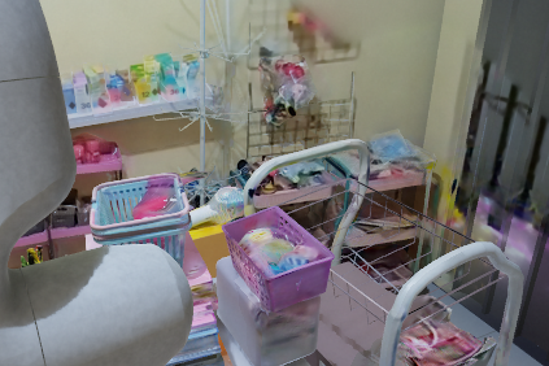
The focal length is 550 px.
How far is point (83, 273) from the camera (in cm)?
41.5
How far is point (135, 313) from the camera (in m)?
0.41
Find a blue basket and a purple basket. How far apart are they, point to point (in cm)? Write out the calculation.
Blue basket: pixel (151, 229), depth ≈ 70.6 cm
Purple basket: pixel (317, 283), depth ≈ 79.8 cm
Offset in the image plane ≈ 24.5 cm
Depth offset = 79.8 - 70.6 = 9.2 cm
Distance = sqrt(offset in the image plane^2 + depth offset^2) = sqrt(24.5^2 + 9.2^2) = 26.2 cm
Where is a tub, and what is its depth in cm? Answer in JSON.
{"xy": [295, 323], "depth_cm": 83.4}
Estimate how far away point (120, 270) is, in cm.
42.1
